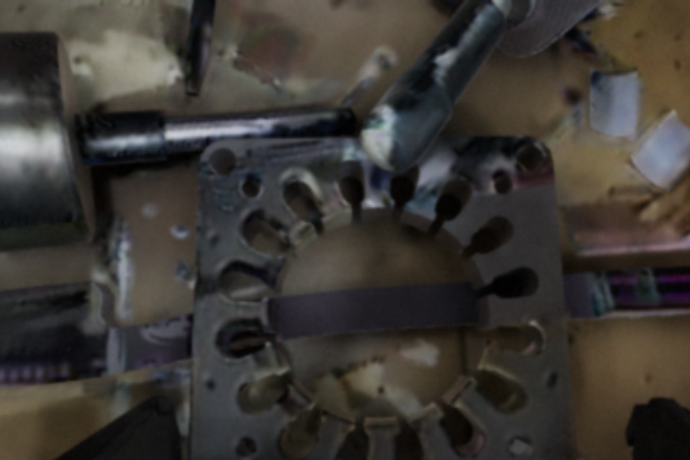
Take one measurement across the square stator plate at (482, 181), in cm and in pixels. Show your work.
Actual size ≈ 7.5 cm
Opposite edges: (193, 310), (565, 310)
Apparent size = 565 - 193 = 372 px
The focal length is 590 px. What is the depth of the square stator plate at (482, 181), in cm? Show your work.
Distance = focal length * actual size / apparent size = 590 * 7.5 / 372 = 11.9 cm
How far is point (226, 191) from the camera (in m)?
0.124
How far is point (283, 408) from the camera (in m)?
0.116
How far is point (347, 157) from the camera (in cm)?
12.5
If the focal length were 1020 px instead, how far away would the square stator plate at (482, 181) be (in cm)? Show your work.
Distance = focal length * actual size / apparent size = 1020 * 7.5 / 372 = 20.6 cm
